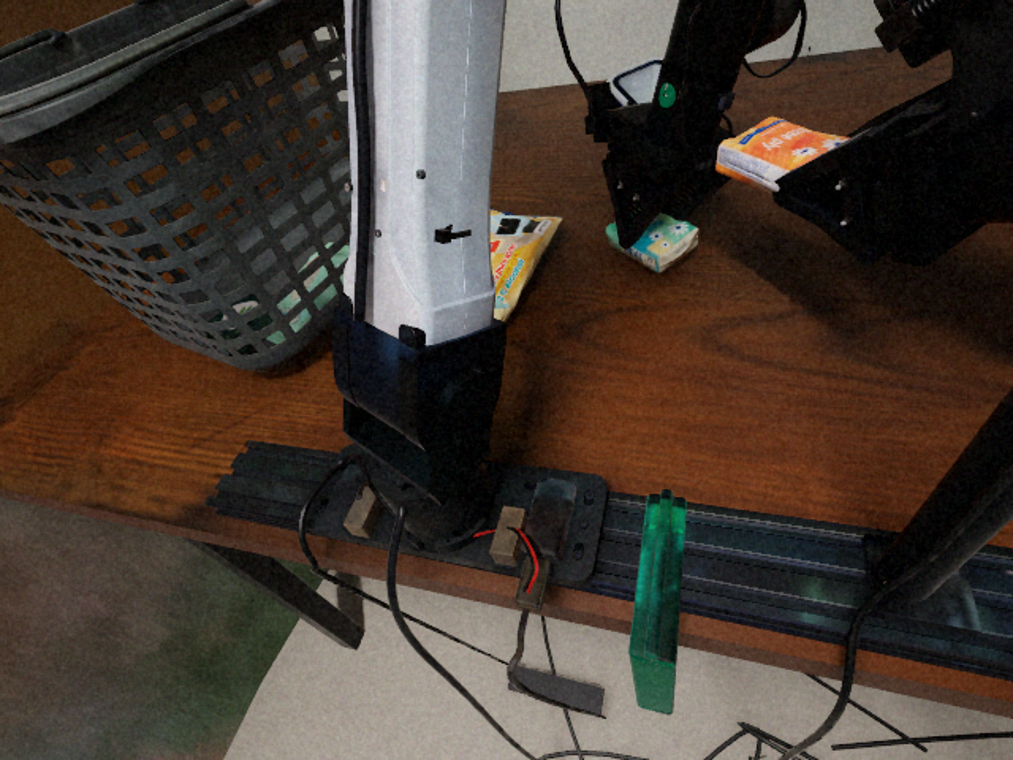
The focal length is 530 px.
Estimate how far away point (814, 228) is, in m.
0.500
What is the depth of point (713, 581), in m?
0.292
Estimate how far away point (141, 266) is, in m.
0.395
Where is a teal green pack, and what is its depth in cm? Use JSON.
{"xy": [676, 238], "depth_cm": 48.2}
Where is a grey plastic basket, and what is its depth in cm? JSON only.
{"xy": [72, 95], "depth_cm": 28.8}
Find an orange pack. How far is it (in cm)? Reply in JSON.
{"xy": [779, 136], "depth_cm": 34.7}
